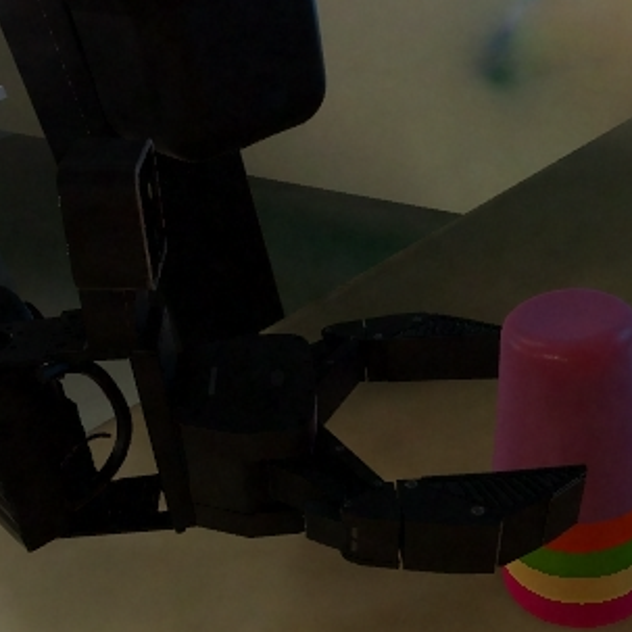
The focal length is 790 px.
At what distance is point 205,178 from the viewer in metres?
0.904

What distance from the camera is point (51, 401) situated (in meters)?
0.342

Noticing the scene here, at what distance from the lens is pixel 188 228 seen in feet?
2.961

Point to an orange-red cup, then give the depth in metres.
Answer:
(626, 532), 0.337 metres

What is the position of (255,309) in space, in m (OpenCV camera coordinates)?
(-0.074, -0.005, 0.987)

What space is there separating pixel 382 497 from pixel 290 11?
21.04 inches

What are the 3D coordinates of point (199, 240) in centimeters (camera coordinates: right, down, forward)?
(-13.1, -8.2, 91.5)

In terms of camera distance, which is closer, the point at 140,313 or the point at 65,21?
the point at 140,313

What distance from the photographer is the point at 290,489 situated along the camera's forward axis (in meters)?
0.310

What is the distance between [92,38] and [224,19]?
0.415 feet

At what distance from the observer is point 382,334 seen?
39.8 cm

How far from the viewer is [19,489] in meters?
0.338

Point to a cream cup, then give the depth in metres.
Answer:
(553, 591), 0.359 metres

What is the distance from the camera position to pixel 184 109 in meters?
0.681

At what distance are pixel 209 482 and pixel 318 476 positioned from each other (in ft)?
0.155

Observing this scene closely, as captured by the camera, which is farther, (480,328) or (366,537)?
(480,328)

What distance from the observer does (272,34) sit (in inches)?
27.71

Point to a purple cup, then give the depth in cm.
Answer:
(557, 409), 31.6 cm

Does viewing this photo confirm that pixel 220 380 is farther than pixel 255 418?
Yes

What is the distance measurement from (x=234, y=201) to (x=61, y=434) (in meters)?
0.617
